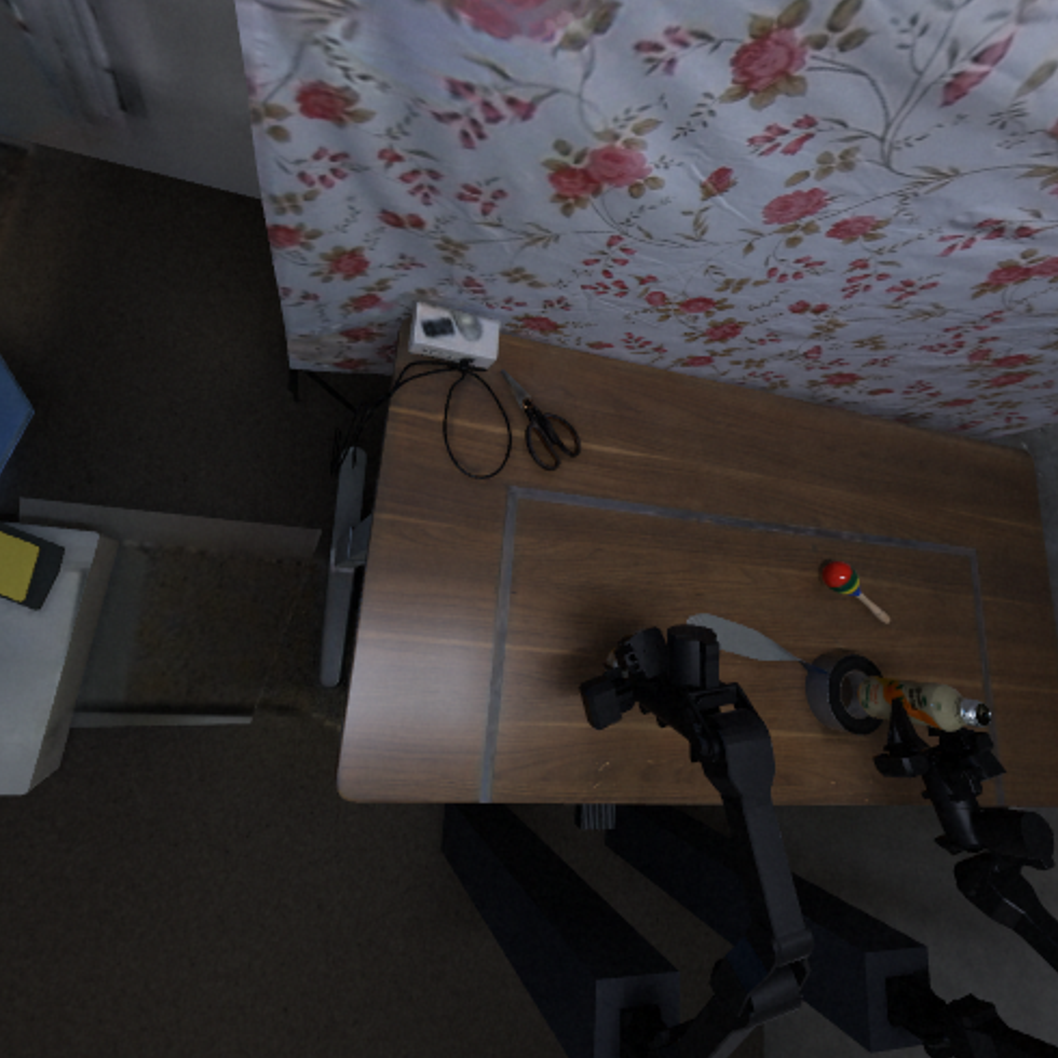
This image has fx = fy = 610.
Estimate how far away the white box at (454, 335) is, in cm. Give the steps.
Actual size ≈ 14.5 cm
Edge pixels: (410, 326), (498, 345)
Size in the image = √((498 − 410)² + (345 − 326)²) = 90 px
Depth = focal length × actual size / size in the image = 610 × 14.5 / 90 = 98.3 cm
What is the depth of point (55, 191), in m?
1.698
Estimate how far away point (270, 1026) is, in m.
1.459
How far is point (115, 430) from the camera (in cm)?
162.1
